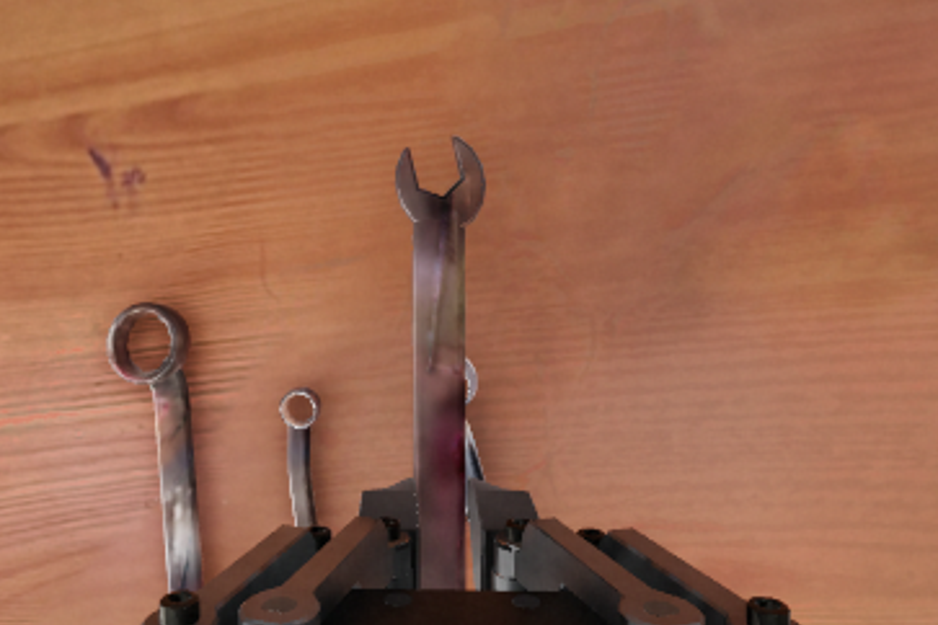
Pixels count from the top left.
- How far in the gripper's pointing direction does the thin spanner @ 301,453 lie beyond the fingertips?
- ~6.0 cm.
- How far in the gripper's pointing direction does the combination spanner @ 174,404 lie beyond the fingertips?
- ~6.9 cm.
- Does the end effector have to travel left to line up with the thin spanner @ 301,453? (Y/N)
- Y.
- State the lateral offset of the combination spanner @ 174,404 with respect to the gripper tips.
- 9.1 cm left.
- What's the image-vertical offset of the combination spanner @ 174,404 from the gripper's line in the wrist camera?
- 0.5 cm up.
